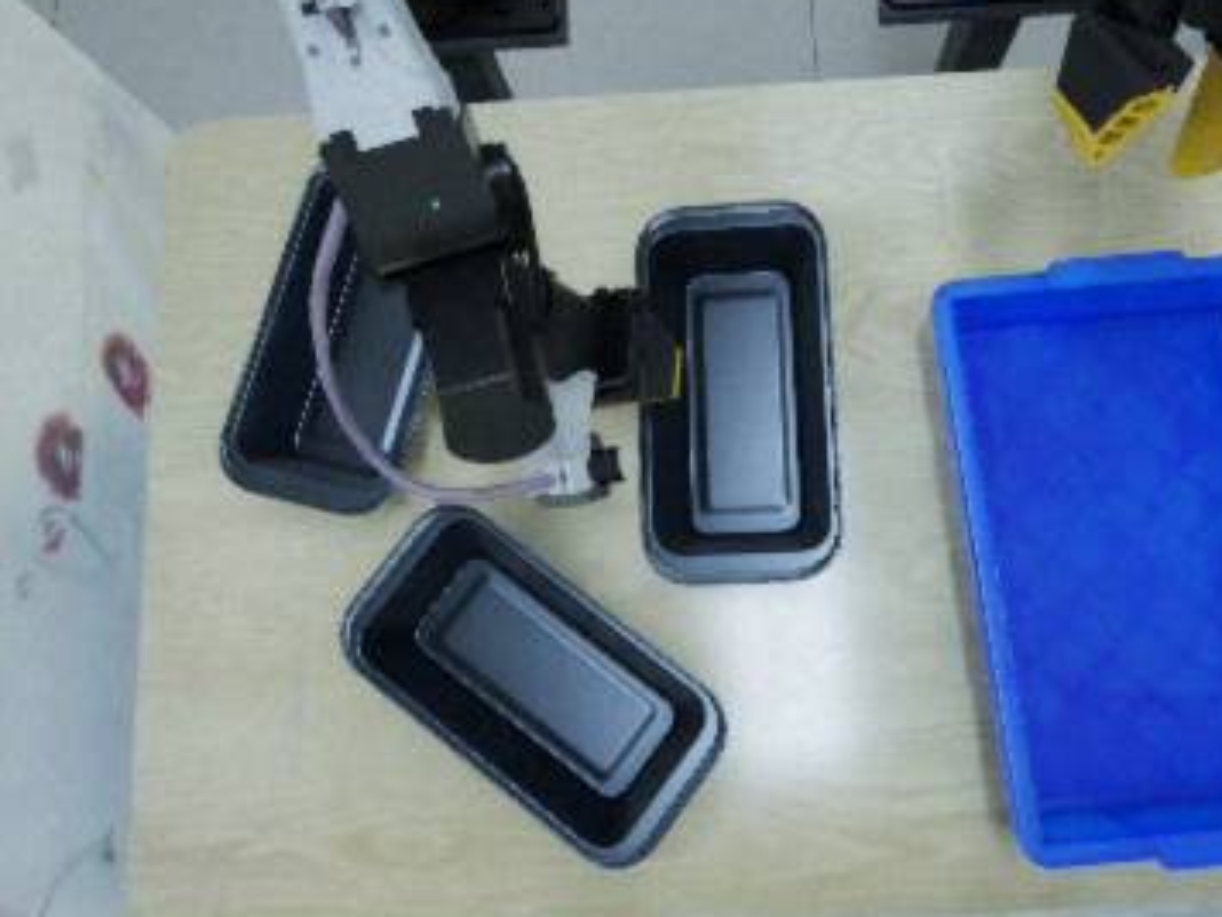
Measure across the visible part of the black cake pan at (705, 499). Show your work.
Physical size: about 25.6 cm
Edges: (723, 203), (745, 583)
Size in pixels = sqrt((745 - 723)^2 + (583 - 203)^2) = 381 px
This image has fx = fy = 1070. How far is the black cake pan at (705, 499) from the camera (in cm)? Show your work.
Distance from the camera = focal length * physical size / size in pixels = 1070 * 25.6 / 381 = 71.9 cm
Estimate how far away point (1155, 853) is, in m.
0.64
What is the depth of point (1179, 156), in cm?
55.9
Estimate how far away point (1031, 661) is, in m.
0.74
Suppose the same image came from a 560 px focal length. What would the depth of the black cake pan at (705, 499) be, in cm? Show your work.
Distance from the camera = focal length * physical size / size in pixels = 560 * 25.6 / 381 = 37.6 cm
